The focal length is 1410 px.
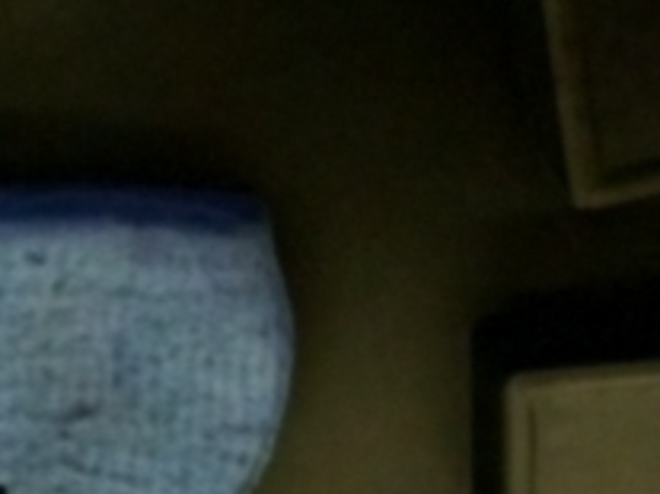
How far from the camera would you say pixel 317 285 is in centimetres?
28.6

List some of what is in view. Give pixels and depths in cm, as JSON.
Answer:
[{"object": "light blue kitchen sponge", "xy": [183, 371], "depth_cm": 26.6}]

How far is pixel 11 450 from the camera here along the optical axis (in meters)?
0.271

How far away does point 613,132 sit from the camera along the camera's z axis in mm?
251

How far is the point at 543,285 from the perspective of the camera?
29.3 cm

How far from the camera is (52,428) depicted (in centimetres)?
27.1

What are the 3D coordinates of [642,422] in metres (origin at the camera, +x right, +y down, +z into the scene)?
(0.059, 0.034, 0.278)

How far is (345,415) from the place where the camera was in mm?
301

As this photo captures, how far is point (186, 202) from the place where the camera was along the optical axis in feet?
0.873

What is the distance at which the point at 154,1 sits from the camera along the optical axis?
0.843ft
